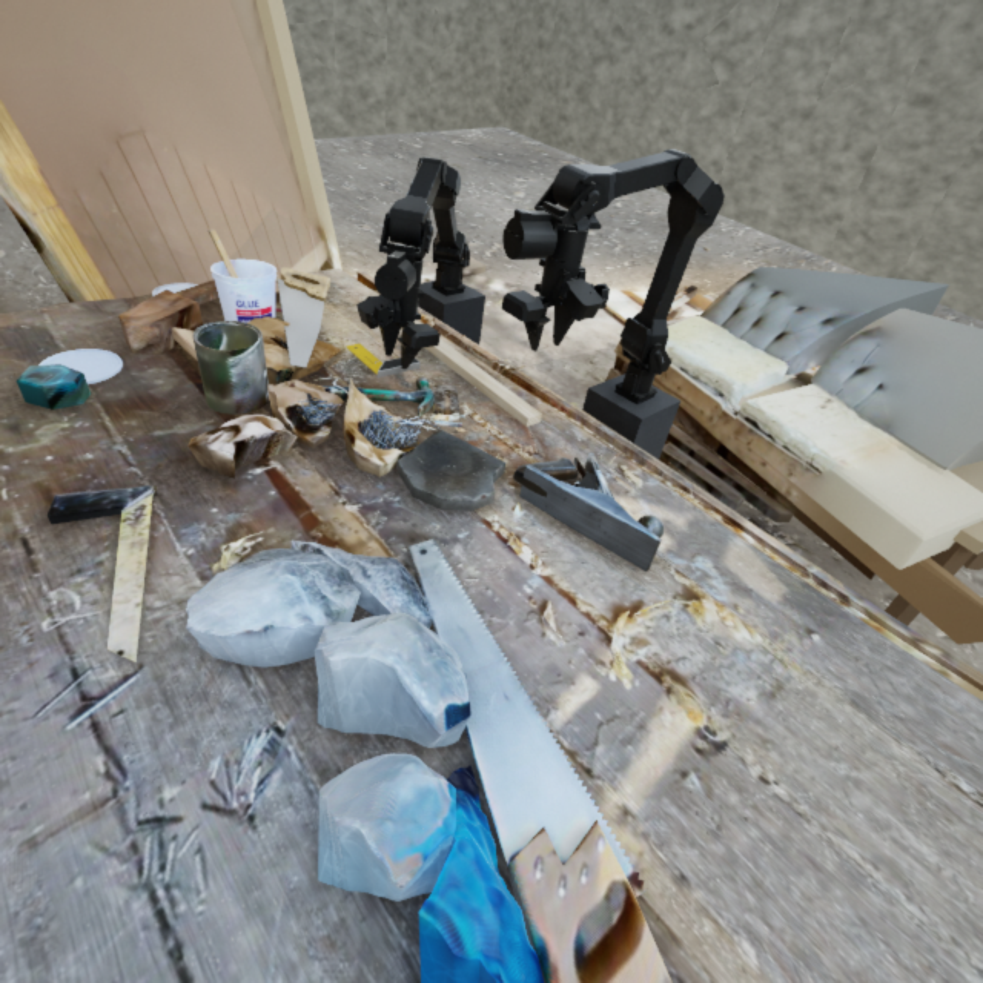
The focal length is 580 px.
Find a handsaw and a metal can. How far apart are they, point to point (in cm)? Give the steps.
Handsaw: pixel (527, 794), depth ≈ 53.1 cm
Metal can: pixel (229, 384), depth ≈ 93.3 cm
Offset in the image plane ≈ 63.8 cm
Depth offset = 93.3 − 53.1 = 40.2 cm
Straight-line distance = √(offset in the image plane² + depth offset²) = √(63.8² + 40.2²) = 75.4 cm
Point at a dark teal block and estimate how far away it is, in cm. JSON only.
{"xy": [51, 395], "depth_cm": 90.4}
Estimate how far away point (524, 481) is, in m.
0.88
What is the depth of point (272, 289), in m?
1.18
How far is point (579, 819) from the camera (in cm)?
52.2
